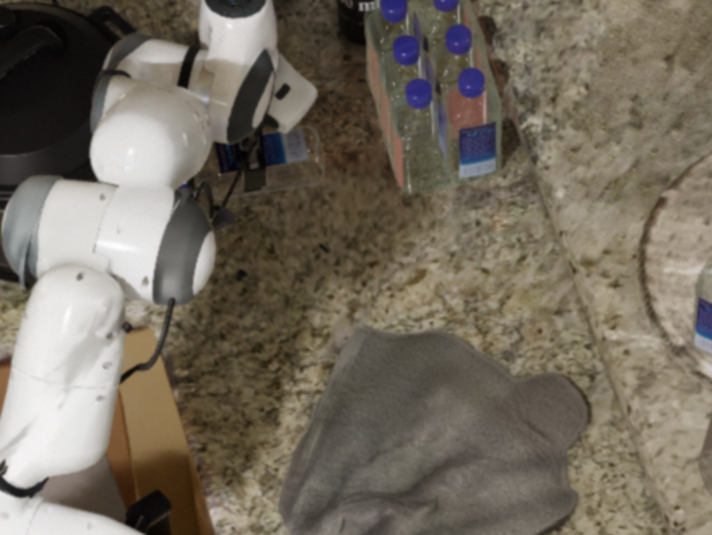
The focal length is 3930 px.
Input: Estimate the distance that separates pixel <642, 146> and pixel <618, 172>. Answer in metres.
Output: 0.04 metres
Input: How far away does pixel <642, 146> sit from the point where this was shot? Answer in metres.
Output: 4.51 metres
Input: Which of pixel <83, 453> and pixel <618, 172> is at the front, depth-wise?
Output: pixel <83, 453>
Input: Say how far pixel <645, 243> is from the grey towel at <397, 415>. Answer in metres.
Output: 0.34 metres
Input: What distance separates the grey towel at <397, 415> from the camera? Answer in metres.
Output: 4.42 metres
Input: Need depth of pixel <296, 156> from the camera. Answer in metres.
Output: 4.58 metres
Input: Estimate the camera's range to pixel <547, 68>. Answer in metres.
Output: 4.57 metres
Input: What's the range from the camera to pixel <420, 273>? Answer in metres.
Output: 4.56 metres
